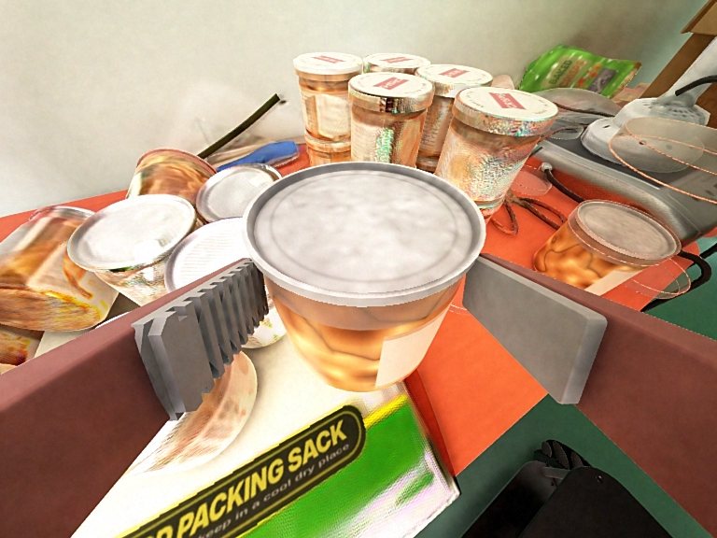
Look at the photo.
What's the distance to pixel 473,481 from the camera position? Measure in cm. 71 cm
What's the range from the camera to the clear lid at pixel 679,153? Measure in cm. 12 cm
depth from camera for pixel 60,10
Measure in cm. 26 cm
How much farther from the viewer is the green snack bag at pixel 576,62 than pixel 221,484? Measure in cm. 43 cm
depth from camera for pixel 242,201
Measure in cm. 21 cm
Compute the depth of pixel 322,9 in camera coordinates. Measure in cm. 36 cm
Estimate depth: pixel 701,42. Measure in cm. 42 cm
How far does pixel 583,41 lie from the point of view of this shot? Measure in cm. 67 cm
